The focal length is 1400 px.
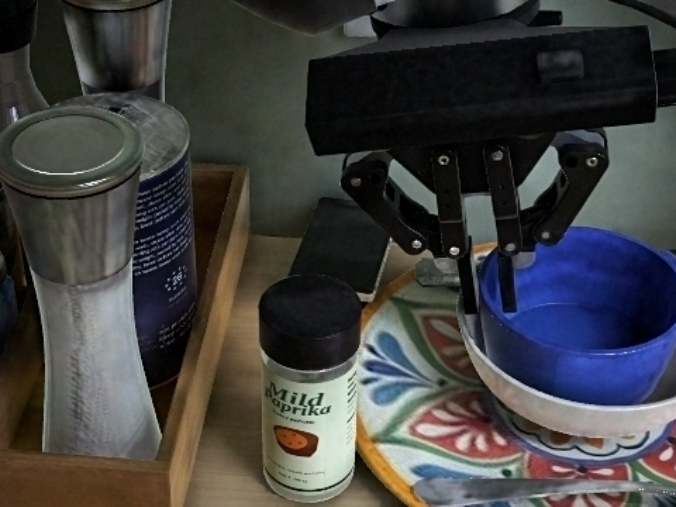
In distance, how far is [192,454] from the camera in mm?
720

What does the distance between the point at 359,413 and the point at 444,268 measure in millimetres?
89

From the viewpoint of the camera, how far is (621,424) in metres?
0.692

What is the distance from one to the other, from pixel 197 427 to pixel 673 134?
331 millimetres

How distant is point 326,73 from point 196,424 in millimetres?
229

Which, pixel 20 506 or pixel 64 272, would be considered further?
pixel 20 506

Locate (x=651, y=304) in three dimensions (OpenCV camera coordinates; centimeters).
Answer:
(17.0, 2.8, 76.0)

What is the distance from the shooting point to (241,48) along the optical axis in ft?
2.694

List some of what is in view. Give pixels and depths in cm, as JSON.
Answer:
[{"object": "small jar", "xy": [324, 417], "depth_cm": 67.2}, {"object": "metal fork", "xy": [435, 486], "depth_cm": 69.3}]

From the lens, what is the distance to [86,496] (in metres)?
0.666

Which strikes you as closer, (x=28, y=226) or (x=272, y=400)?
(x=28, y=226)

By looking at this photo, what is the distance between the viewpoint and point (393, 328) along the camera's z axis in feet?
2.612

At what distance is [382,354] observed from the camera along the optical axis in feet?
2.553

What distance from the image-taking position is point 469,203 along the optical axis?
873 mm

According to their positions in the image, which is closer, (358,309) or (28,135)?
(28,135)

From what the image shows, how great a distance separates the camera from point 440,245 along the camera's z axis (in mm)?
712

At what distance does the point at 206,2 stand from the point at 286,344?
250mm

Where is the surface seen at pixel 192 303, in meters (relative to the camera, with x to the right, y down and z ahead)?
(-0.079, 0.027, 0.757)
